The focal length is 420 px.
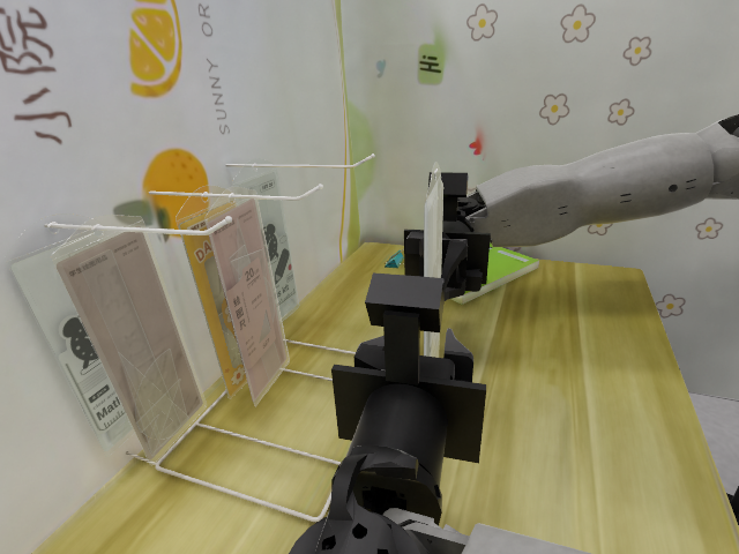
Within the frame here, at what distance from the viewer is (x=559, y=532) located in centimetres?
37.8

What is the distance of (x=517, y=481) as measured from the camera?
426mm

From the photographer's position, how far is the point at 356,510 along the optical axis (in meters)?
0.18

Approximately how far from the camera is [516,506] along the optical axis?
403 millimetres

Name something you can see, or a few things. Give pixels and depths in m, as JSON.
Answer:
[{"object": "pink ruler set packet", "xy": [263, 364], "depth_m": 0.477}, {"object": "translucent ruler set packet", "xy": [129, 304], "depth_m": 0.364}]

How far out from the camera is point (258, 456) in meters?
0.47

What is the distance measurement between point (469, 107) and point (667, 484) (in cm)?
67.9

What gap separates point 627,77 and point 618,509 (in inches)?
26.58

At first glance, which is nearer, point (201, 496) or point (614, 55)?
point (201, 496)

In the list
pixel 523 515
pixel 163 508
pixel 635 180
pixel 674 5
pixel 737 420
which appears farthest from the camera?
pixel 737 420

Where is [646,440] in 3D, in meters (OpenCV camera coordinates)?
(0.307, 0.181, 0.461)

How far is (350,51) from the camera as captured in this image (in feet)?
2.76

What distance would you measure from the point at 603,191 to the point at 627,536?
386mm

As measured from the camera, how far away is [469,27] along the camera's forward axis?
756 millimetres

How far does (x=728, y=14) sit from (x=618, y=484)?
713mm

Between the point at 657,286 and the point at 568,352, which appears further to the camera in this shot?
the point at 657,286

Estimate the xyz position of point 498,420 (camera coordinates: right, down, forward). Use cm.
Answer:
(15.5, 17.3, 49.9)

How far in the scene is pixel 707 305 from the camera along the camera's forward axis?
2.721 ft
